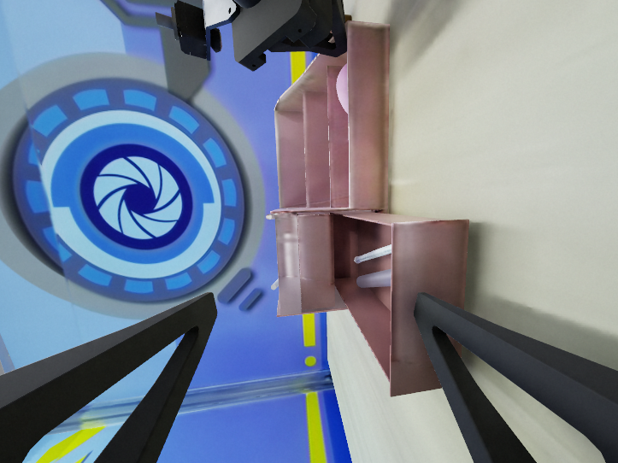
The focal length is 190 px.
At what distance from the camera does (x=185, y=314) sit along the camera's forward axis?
7.6 centimetres

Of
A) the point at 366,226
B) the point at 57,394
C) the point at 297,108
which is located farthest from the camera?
the point at 297,108

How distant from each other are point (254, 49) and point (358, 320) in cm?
21.3

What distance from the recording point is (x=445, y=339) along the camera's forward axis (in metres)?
0.078

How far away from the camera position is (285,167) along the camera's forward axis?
1.073ft

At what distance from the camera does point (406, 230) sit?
0.090 m

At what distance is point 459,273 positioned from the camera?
3.76 inches

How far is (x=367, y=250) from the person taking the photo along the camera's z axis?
22.3cm

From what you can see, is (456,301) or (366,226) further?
(366,226)

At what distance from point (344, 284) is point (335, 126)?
0.615ft

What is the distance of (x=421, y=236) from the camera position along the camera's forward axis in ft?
0.299

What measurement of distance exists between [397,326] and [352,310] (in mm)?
88

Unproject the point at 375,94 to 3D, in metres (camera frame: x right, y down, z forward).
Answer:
(0.063, -0.123, 0.170)

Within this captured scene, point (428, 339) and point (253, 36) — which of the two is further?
point (253, 36)

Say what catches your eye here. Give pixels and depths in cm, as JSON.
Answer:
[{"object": "silver cylinder", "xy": [383, 281], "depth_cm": 15.8}]

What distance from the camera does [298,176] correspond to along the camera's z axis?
331 millimetres

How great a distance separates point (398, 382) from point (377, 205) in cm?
13.4

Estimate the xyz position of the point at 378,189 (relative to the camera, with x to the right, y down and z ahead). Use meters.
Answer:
(0.069, -0.040, 0.181)
